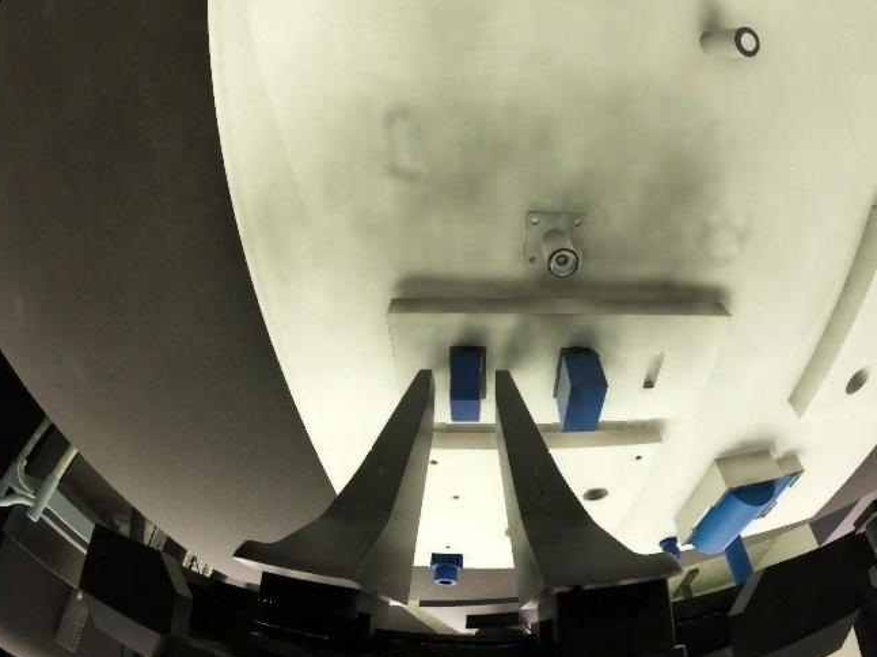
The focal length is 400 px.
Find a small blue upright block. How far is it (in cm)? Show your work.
Position in the image: (467, 386)
Opposite edges: (464, 351), (464, 421)
Apparent span = 421 - 351 = 70 px
True span ≈ 2.2 cm
Depth = focal length * true span / apparent span = 400 * 2.2 / 70 = 12.6 cm
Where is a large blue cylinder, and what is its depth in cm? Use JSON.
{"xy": [713, 523], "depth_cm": 17.9}
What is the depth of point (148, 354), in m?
0.152
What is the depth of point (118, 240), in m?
0.117
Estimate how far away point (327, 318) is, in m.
0.132
